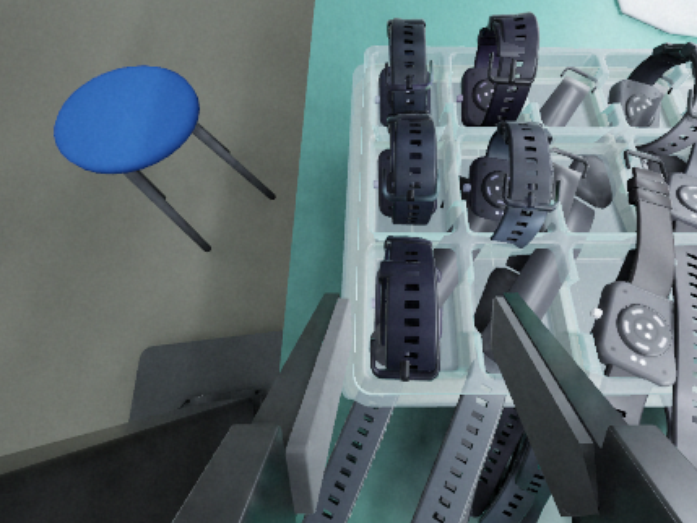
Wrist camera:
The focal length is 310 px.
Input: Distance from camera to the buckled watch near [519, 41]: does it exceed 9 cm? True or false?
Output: True
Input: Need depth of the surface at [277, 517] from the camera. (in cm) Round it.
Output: 5 cm
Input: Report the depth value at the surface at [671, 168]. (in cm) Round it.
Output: 17 cm
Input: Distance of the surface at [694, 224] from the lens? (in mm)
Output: 141 mm
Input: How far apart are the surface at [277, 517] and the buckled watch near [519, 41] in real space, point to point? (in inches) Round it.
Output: 8 in
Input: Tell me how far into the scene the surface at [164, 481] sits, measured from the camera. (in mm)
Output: 584 mm
